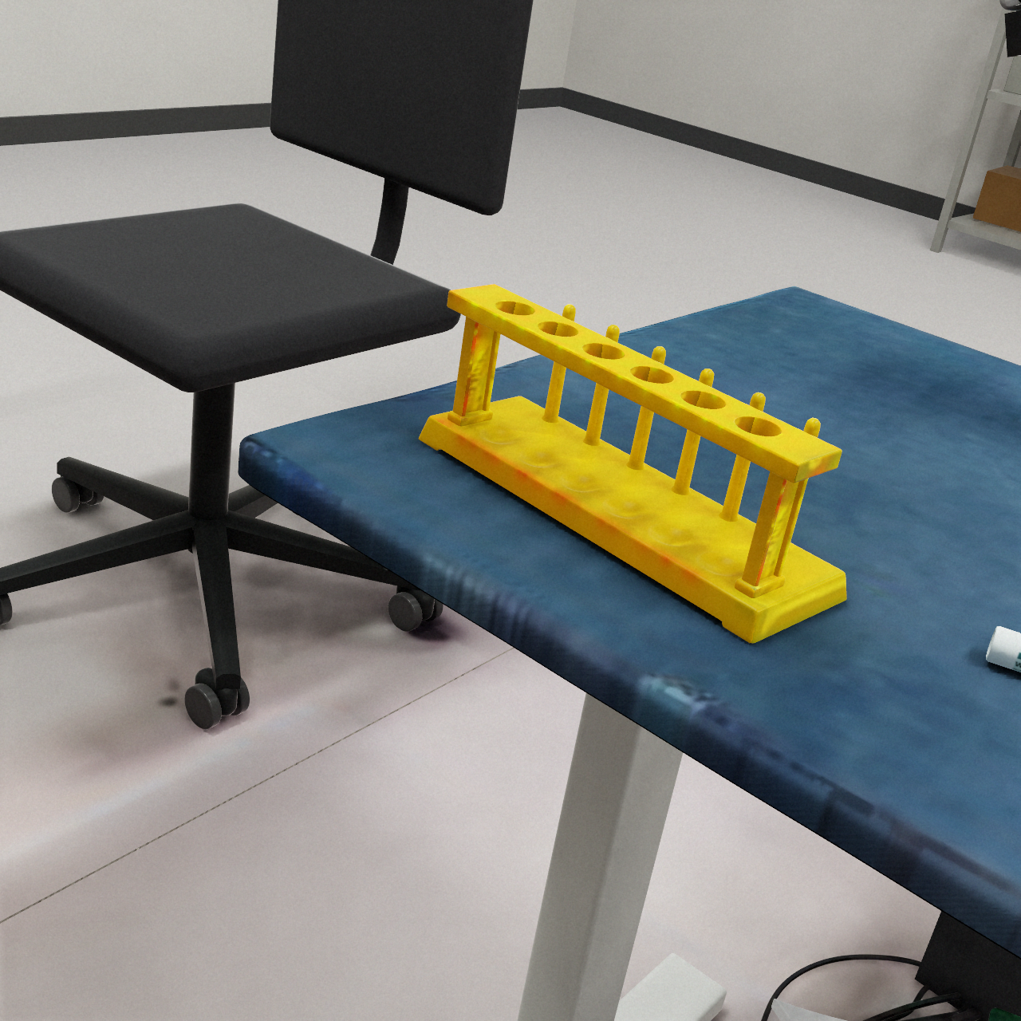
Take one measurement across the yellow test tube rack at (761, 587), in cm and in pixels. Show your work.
Actual size ≈ 9.3 cm
Opposite edges: (589, 539), (689, 377)
Size in pixels = √((689 - 589)² + (539 - 377)²) = 190 px
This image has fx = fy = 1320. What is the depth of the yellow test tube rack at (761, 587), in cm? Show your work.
Distance from the camera = focal length × actual size / size in pixels = 1320 × 9.3 / 190 = 64.6 cm
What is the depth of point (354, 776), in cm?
158.4
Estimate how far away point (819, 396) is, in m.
0.888
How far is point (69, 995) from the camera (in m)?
1.242
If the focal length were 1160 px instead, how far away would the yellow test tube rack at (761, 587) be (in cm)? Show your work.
Distance from the camera = focal length × actual size / size in pixels = 1160 × 9.3 / 190 = 56.8 cm
